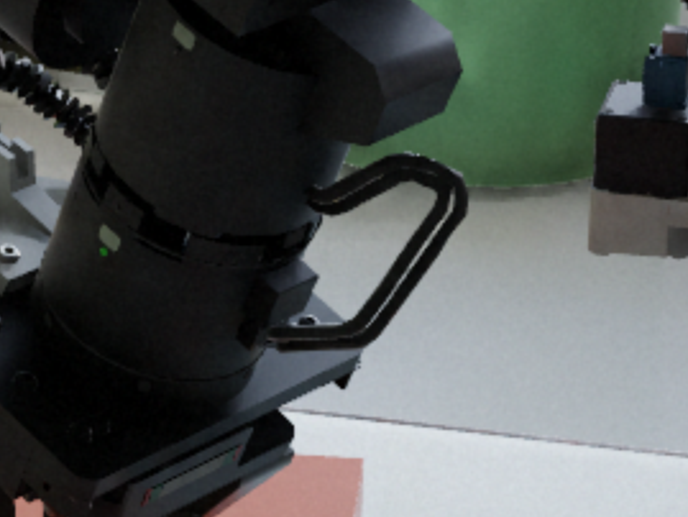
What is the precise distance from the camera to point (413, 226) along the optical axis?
2.670 metres

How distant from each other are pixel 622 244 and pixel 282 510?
132 millimetres

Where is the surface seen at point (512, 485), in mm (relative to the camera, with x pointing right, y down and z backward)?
(62, 83, -1383)

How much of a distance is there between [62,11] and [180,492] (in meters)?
0.119

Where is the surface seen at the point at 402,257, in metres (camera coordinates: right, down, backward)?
(0.013, 0.000, -0.835)

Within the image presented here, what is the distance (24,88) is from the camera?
93.7 centimetres

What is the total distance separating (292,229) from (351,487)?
0.266 m

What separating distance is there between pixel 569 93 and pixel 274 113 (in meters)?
1.895

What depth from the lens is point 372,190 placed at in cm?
83.8

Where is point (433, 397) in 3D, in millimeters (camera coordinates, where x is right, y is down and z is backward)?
(57, 89, -2412)

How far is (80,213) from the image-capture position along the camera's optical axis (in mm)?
869

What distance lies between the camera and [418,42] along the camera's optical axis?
82.8cm

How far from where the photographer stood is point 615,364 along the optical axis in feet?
8.093

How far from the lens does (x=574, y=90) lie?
2.715m

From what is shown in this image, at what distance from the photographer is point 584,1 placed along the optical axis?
2.691m

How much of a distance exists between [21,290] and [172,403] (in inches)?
1.91

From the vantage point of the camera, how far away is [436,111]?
2.756ft
